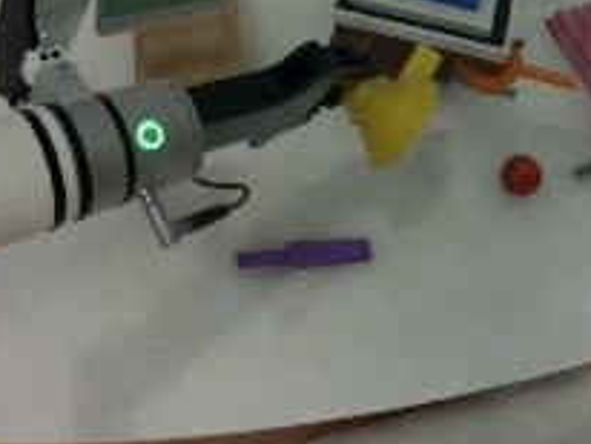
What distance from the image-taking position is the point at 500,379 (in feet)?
1.686

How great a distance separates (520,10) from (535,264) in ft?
0.888

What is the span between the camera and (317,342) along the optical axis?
53.5 cm

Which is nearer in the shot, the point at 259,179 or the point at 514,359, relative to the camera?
the point at 514,359

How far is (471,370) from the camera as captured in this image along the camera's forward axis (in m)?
0.518

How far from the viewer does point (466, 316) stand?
531 millimetres

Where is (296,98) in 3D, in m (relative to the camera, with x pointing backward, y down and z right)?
(-0.357, -0.069, 0.001)

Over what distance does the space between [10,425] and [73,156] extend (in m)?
0.377

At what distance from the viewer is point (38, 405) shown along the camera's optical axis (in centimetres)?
53.4

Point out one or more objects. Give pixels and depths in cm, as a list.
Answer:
- purple tapered block (345, 253): 54.3 cm
- rack (575, 35): 57.6 cm
- orange container (492, 81): 46.8 cm
- funnel (391, 118): 40.6 cm
- square-topped stand (193, 58): 58.4 cm

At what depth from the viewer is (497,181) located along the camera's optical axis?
22.11 inches

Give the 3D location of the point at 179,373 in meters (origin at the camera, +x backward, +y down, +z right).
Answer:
(-0.535, 0.131, -0.100)

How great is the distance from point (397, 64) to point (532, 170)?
0.160 m

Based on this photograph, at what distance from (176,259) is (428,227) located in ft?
0.733

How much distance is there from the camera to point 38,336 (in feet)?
1.809

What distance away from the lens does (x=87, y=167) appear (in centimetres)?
27.2

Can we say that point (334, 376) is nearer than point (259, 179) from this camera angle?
Yes

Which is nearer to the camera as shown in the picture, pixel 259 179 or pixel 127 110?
pixel 127 110
